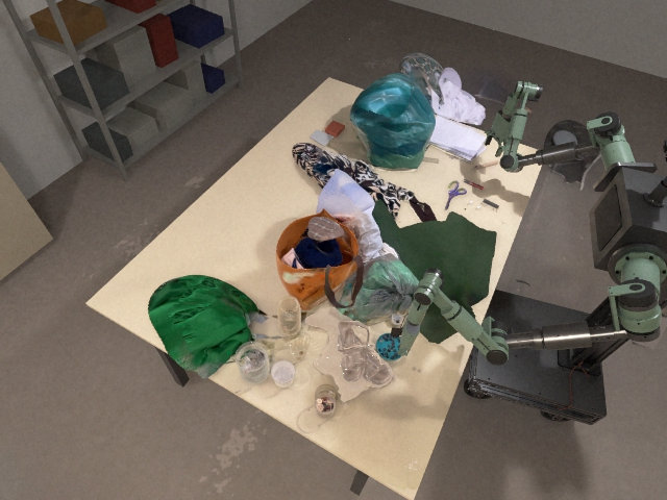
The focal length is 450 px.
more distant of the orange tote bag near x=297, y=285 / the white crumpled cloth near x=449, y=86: The white crumpled cloth.
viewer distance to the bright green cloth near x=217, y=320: 1.5 m.
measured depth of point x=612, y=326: 1.2 m.
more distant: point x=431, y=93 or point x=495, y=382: Point x=431, y=93.
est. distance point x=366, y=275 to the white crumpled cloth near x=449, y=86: 1.5 m.
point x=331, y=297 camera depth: 1.4 m.
